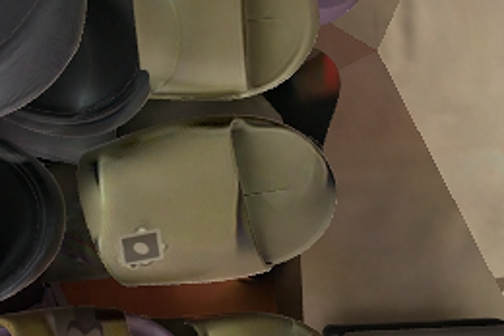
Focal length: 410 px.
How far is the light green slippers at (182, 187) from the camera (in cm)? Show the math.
Actual size: about 9.5 cm
Endpoints: (179, 120), (187, 283)
Size in pixels = sqrt((187 - 179)^2 + (283 - 120)^2) = 163 px
Depth = focal length * actual size / size in pixels = 410 * 9.5 / 163 = 23.9 cm
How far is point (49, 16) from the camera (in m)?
0.115
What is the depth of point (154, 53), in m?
0.200
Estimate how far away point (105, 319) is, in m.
0.240
